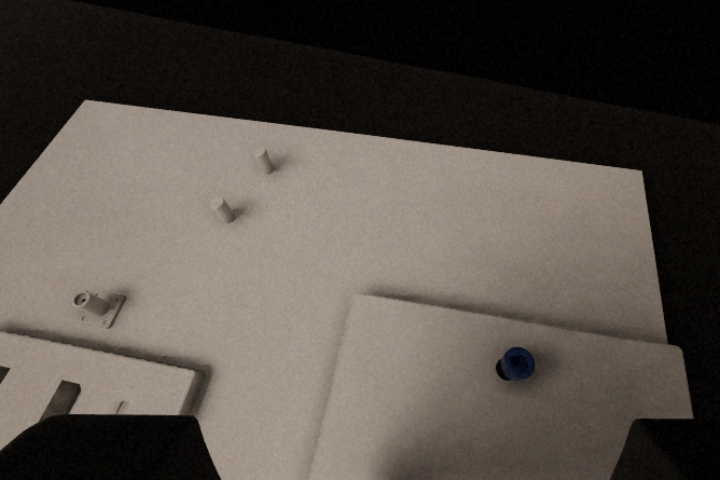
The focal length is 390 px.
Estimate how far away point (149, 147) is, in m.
0.262
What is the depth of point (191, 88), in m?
0.299
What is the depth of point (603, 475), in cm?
15.3
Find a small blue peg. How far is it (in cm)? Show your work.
Position in the image: (520, 367)
Edges: (516, 347), (516, 381)
Apparent span = 381 − 347 = 34 px
True span ≈ 1.3 cm
Distance from the camera = focal length × true span / apparent span = 390 × 1.3 / 34 = 14.9 cm
